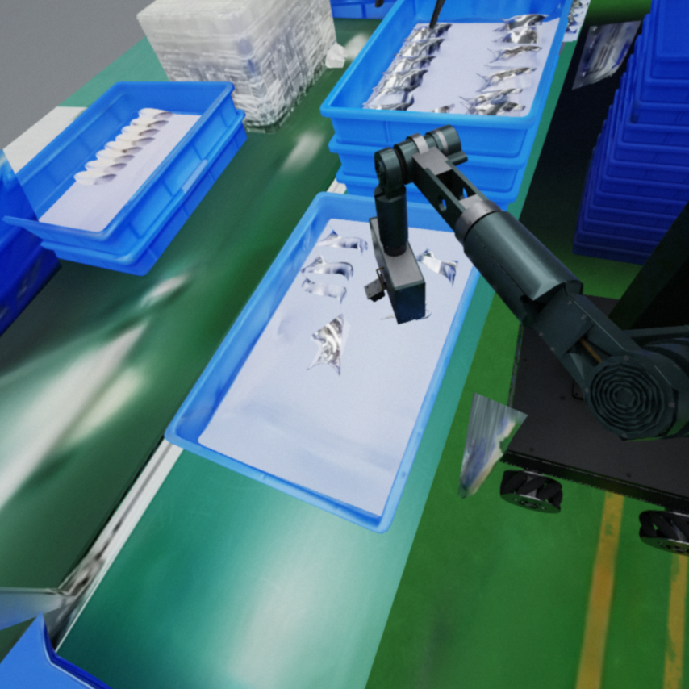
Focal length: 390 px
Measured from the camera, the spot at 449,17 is nine hundred sixty-seven millimetres away.
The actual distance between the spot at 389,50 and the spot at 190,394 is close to eight hundred eighty-four millimetres.
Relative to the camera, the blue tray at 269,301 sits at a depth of seven hundred forty-seven millimetres.
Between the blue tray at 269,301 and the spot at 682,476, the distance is one thousand thirty-one millimetres.
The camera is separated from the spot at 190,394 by six hundred twenty-seven millimetres.
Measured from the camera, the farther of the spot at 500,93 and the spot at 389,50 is the spot at 389,50.
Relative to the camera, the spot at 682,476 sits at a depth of nine hundred five millimetres.
